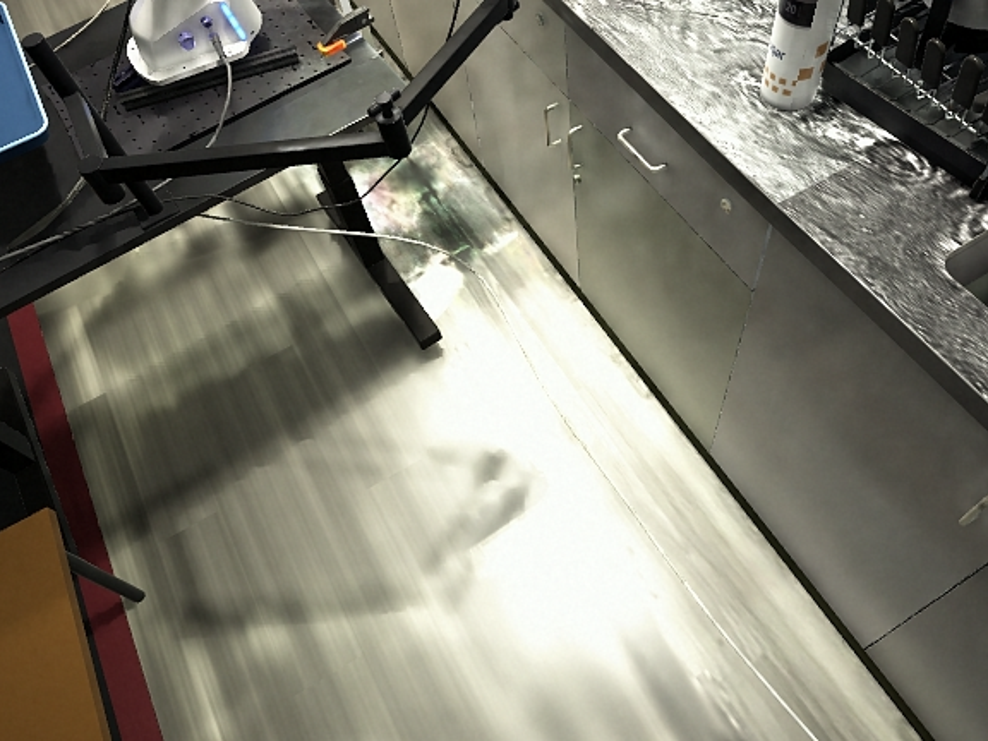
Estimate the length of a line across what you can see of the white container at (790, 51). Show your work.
Real span ≈ 7.5 cm
Endpoints: (768, 47), (826, 59)
Apparent span = √((826 - 768)² + (59 - 47)²) = 59 px
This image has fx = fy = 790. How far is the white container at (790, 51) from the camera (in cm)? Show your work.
Distance from the camera = focal length × real span / apparent span = 790 × 7.5 / 59 = 100.4 cm
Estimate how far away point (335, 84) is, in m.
1.28
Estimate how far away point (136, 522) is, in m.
1.77
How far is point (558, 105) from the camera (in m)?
1.49
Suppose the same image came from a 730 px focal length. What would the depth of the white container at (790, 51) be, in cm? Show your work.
Distance from the camera = focal length × real span / apparent span = 730 × 7.5 / 59 = 92.8 cm
